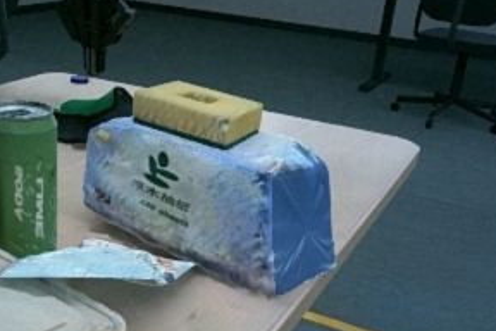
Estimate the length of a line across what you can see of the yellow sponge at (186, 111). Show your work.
Actual size ≈ 12.1 cm
Edges: (132, 97), (258, 131)
Apparent size = √((258 - 132)² + (131 - 97)²) = 131 px
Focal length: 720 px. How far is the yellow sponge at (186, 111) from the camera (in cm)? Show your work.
Distance from the camera = focal length · actual size / apparent size = 720 · 12.1 / 131 = 66.5 cm
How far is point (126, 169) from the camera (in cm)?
67.8
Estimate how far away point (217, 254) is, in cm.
63.8
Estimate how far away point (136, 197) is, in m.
0.679
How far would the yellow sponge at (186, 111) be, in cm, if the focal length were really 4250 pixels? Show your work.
Distance from the camera = focal length · actual size / apparent size = 4250 · 12.1 / 131 = 392.6 cm
